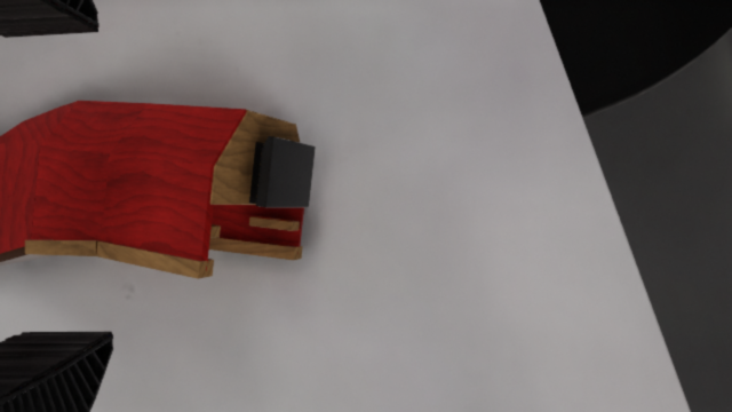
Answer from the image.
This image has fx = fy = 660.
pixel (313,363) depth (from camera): 0.292 meters.
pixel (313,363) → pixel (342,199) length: 0.073 meters.
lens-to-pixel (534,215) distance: 0.285 meters.
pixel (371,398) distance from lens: 0.293 meters.
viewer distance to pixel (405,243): 0.287 meters.
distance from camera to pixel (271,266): 0.288 meters.
